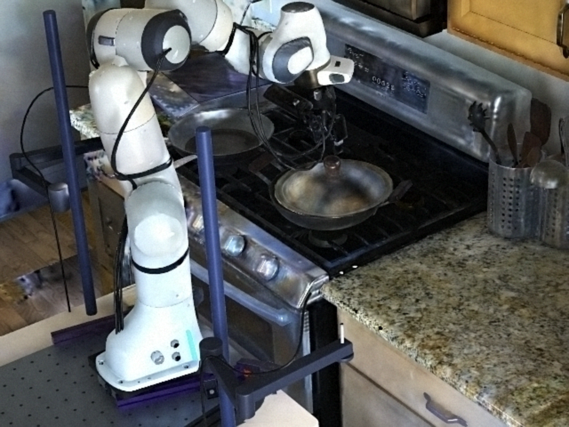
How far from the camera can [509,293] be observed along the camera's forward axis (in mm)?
2699

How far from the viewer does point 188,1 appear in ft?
7.774

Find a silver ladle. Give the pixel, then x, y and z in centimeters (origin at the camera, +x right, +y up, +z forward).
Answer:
(549, 176), at (54.8, 7.6, 265.9)

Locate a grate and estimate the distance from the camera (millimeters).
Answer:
[398,237], 2870 millimeters

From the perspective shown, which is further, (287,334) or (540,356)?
(287,334)

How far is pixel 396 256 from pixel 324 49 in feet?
1.609

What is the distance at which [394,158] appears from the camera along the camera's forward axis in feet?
10.420

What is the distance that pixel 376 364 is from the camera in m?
2.710

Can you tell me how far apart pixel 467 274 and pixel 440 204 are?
0.266 meters

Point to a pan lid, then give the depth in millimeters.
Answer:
(307, 195), 2853 millimeters

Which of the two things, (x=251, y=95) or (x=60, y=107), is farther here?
(x=251, y=95)

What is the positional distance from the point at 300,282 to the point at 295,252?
0.330ft

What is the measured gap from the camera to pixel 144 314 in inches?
99.62

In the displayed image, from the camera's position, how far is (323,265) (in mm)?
2786

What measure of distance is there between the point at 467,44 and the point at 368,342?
848 millimetres

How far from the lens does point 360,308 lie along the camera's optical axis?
267.8cm

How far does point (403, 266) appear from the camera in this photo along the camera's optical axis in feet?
9.218

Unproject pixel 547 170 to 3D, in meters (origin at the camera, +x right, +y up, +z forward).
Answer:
(0.543, 0.089, 2.664)

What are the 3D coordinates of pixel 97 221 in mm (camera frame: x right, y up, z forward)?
(-539, -24, 3708)
